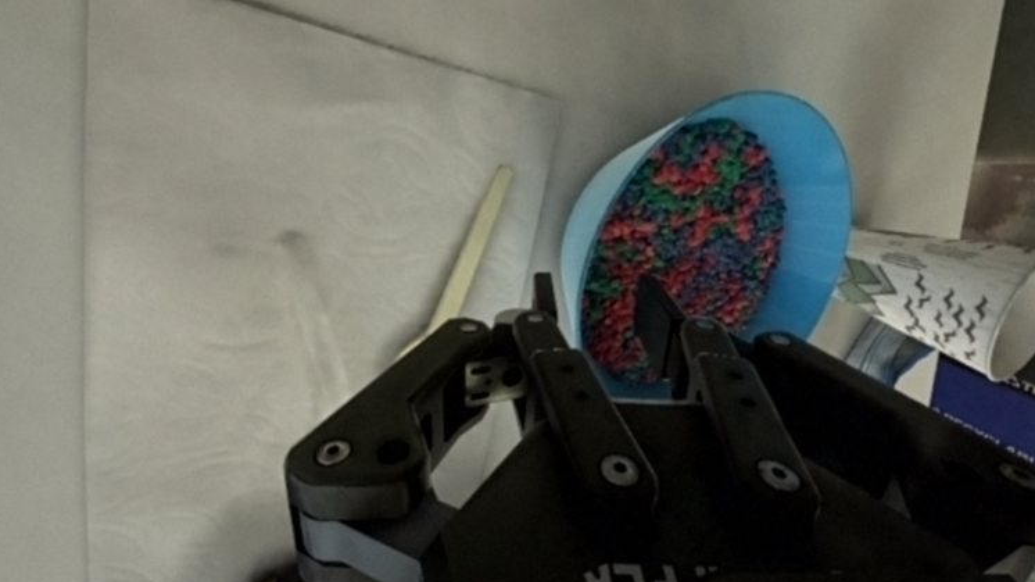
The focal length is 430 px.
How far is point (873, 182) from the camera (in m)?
0.354
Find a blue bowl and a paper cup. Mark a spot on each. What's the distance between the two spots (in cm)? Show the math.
Blue bowl: pixel (795, 289), depth ≈ 26.1 cm
Paper cup: pixel (999, 291), depth ≈ 25.1 cm
Offset across the image ≈ 11.2 cm
Depth offset = 26.1 − 25.1 = 1.0 cm
Straight-line distance = √(offset across the image² + depth offset²) = √(11.2² + 1.0²) = 11.2 cm
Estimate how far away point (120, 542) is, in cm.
19.1
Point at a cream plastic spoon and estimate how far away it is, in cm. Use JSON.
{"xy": [454, 286], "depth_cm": 21.3}
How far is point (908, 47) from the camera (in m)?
0.322
